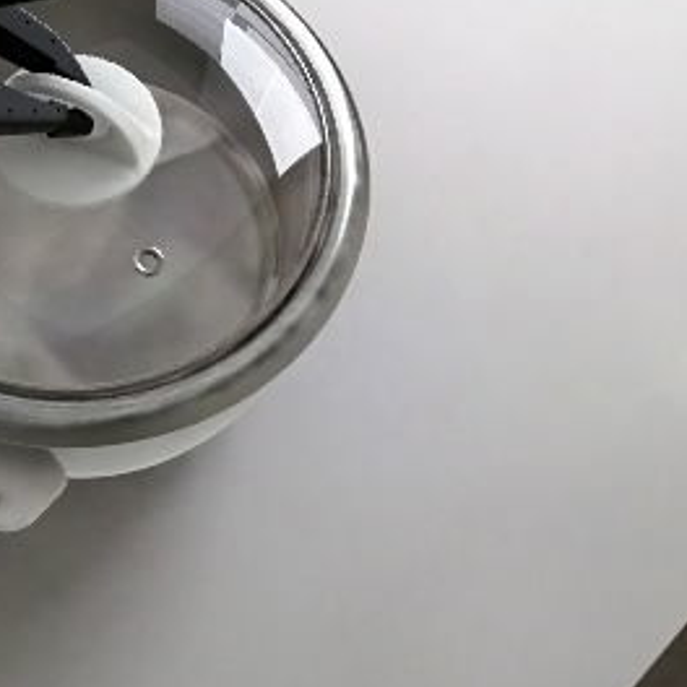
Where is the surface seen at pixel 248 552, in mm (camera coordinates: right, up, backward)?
(-46, -103, -699)

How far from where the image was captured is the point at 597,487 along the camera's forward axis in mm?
734

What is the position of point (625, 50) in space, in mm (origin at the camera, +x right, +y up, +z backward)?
(169, 176, -827)

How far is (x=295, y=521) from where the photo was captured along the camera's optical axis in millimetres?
707

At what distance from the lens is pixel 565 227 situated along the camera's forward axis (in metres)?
0.782

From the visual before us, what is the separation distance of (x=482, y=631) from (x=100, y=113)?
334 mm

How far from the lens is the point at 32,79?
0.511 metres

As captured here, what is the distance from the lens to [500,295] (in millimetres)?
763

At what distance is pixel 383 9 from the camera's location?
813mm

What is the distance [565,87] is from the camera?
81.3cm

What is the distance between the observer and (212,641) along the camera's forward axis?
68.3 centimetres

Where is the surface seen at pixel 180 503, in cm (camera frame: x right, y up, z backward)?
(-7.9, -7.8, -70.3)

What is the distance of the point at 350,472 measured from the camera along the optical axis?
719 millimetres
